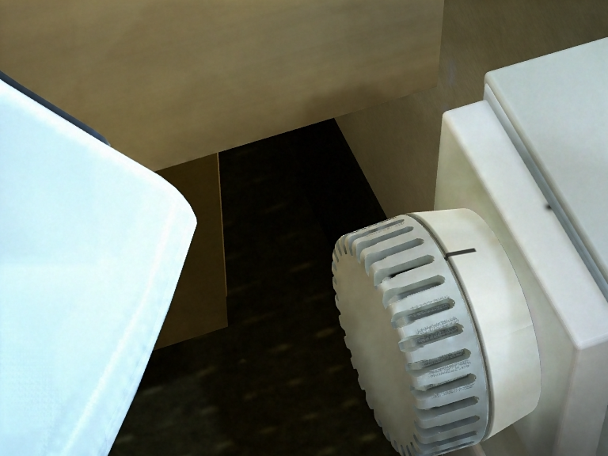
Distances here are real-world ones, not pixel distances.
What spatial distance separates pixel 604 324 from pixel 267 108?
151 mm

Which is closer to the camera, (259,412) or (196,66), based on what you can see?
(196,66)

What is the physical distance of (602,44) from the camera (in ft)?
1.563

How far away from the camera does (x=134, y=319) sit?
198mm

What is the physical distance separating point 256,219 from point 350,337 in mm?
705

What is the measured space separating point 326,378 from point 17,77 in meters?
0.642

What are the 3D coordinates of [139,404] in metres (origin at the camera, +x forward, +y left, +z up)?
(1.110, 0.097, -0.104)

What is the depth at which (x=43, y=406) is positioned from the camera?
193 mm

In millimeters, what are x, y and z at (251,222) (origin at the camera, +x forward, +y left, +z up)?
(1190, 33, 3)

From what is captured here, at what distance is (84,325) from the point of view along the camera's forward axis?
0.194m

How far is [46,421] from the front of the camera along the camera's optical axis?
7.60 inches

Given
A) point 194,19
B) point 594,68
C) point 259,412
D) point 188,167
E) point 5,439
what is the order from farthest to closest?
point 259,412, point 188,167, point 194,19, point 594,68, point 5,439

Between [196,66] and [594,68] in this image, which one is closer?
[594,68]

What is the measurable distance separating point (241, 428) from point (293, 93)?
57.7cm

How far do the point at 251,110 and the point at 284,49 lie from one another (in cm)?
2.4

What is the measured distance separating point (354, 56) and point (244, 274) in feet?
2.069

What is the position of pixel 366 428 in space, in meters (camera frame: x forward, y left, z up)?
(1.098, -0.036, -0.117)

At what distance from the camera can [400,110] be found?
3.192ft

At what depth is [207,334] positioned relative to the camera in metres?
1.139

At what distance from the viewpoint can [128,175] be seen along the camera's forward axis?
0.196 meters

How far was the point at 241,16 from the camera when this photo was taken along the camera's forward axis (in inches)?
20.13

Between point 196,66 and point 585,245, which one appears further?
point 196,66

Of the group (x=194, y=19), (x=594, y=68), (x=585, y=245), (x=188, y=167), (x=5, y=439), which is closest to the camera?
(x=5, y=439)
